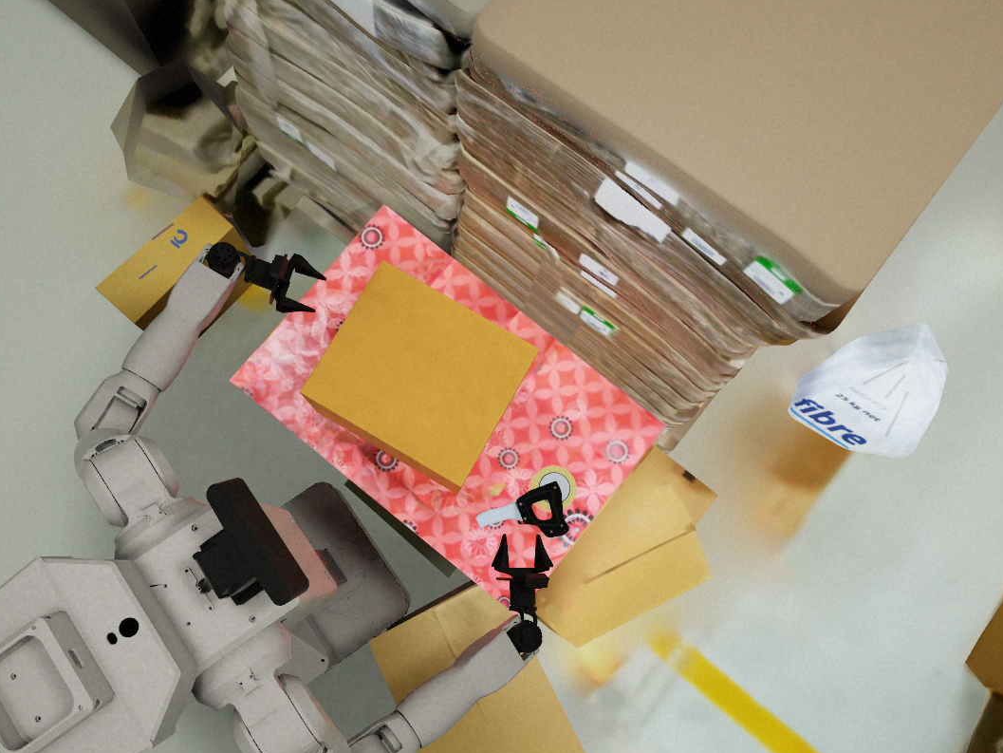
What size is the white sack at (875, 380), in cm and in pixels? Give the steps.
True size: about 41.2 cm
Endpoints: (839, 445), (908, 325)
Apparent size = sqrt((908 - 839)^2 + (445 - 325)^2) = 138 px
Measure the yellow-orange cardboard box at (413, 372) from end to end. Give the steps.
True size: about 41.2 cm
Endpoints: (338, 330), (499, 422)
Apparent size = sqrt((499 - 338)^2 + (422 - 330)^2) = 185 px
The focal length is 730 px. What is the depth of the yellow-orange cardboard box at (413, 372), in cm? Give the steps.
Depth = focal length * true size / apparent size = 730 * 41.2 / 185 = 162.6 cm
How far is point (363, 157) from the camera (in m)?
1.929
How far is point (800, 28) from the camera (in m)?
1.138
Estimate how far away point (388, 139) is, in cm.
178.5
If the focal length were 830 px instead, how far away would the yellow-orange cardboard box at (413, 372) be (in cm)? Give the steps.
Depth = focal length * true size / apparent size = 830 * 41.2 / 185 = 184.8 cm
